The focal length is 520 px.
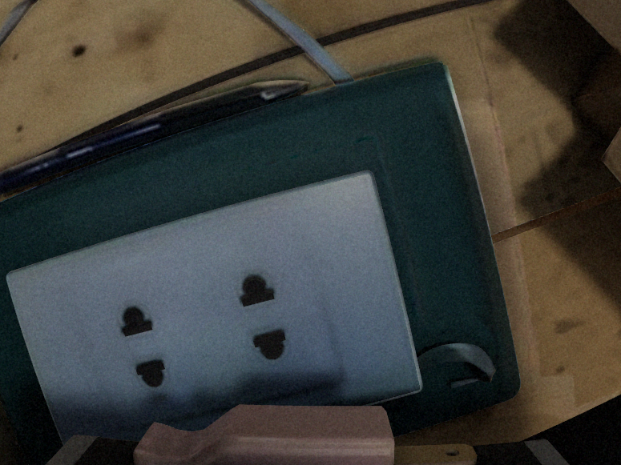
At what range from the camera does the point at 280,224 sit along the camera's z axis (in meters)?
0.145

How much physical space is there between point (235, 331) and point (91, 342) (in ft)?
0.148

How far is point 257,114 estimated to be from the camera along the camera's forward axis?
18.1 centimetres

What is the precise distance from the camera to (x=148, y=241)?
0.477 feet

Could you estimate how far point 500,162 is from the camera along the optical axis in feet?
0.647

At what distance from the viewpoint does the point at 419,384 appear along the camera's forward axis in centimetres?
14.8

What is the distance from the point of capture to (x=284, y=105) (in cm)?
18.1

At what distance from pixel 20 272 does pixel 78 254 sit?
22 mm

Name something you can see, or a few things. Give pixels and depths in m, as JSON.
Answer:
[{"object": "pink plug", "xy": [284, 459], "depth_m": 0.075}, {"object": "blue pen", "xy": [71, 153], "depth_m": 0.185}, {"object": "grey ribbon", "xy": [438, 358], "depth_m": 0.174}]

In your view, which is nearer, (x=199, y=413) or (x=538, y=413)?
(x=199, y=413)

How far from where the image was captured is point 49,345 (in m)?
0.147

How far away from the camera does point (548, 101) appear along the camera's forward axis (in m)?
0.195

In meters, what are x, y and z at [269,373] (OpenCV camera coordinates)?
(-0.012, 0.041, 0.147)

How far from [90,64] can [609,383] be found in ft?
0.865

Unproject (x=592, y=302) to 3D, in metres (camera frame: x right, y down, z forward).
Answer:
(0.122, 0.029, 0.202)

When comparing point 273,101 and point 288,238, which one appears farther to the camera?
point 273,101

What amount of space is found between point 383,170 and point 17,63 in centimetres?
15.9
